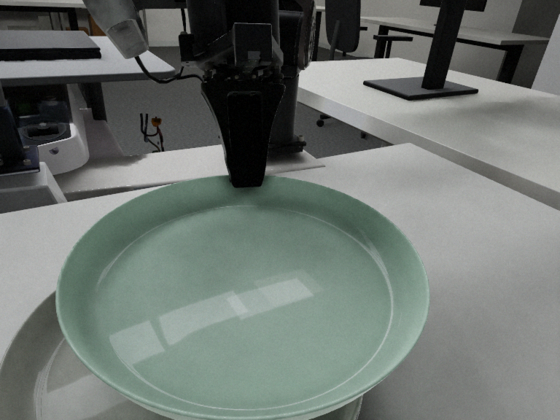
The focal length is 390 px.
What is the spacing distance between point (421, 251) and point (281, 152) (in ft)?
0.731

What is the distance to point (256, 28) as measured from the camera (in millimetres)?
201

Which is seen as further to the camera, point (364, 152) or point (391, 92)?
point (391, 92)

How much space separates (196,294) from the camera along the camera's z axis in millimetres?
203

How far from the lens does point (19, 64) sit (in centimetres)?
60.4

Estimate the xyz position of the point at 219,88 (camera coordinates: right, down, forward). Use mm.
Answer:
(-38, -77, 246)

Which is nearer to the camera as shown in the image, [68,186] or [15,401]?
[15,401]

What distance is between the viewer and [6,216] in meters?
0.355

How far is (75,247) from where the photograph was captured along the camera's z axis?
20.2 cm

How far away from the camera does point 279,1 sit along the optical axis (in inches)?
17.92

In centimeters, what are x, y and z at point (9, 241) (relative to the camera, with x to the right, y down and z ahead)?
(-22.4, 2.6, 32.2)

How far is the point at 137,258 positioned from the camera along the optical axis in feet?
0.739

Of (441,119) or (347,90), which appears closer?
(441,119)

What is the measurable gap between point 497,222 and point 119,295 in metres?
0.368

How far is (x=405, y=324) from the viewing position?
187 mm

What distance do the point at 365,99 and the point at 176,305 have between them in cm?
70.8

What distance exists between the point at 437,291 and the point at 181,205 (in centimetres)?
20.4

